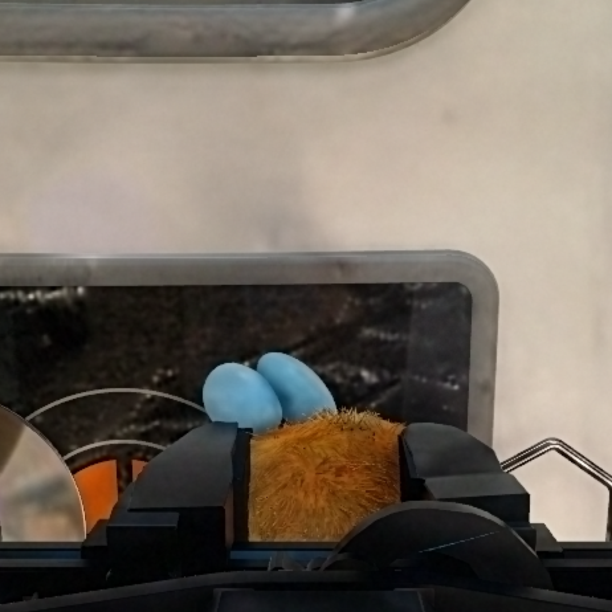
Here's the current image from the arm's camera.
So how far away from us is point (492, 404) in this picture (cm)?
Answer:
22.8 cm
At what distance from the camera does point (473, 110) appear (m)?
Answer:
0.214 m
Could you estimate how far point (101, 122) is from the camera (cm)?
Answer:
21.4 cm
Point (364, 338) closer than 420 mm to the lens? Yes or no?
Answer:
yes
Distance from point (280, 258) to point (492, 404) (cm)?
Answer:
7.2 cm
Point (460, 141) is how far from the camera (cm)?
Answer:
21.6 cm
